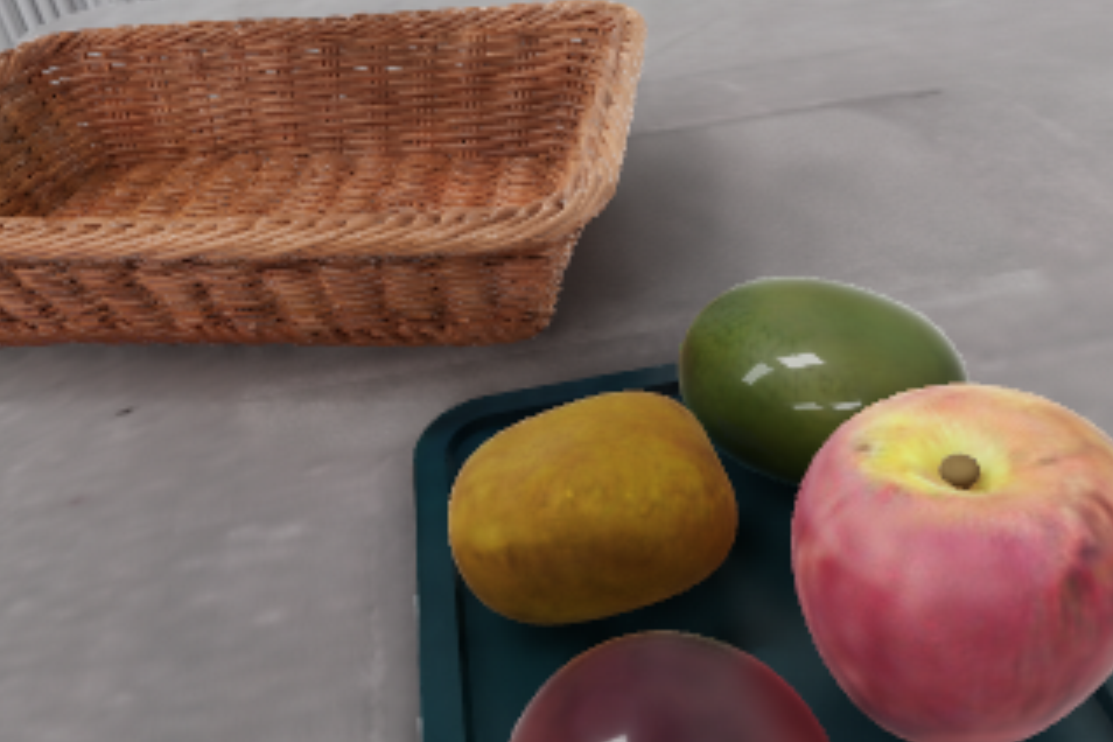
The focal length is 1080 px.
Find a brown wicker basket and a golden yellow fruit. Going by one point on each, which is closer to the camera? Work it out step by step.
Brown wicker basket: pixel (316, 222), depth ~ 33.8 cm
Golden yellow fruit: pixel (666, 512), depth ~ 24.6 cm
Depths: 24.6 < 33.8
Answer: golden yellow fruit
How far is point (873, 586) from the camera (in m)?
0.197
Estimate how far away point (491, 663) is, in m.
0.268
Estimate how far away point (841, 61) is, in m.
0.553
